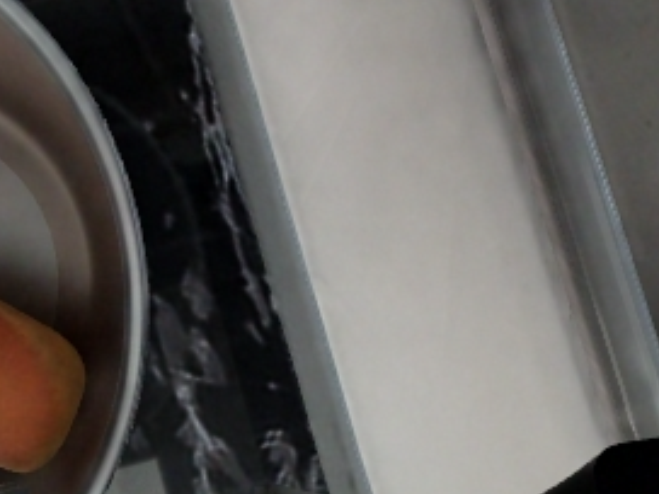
line length the surface at 604,98 to the surface at 400,153: 10 centimetres
the surface at 604,98 camera distance: 23 centimetres
the surface at 146,3 depth (from camera): 15 centimetres
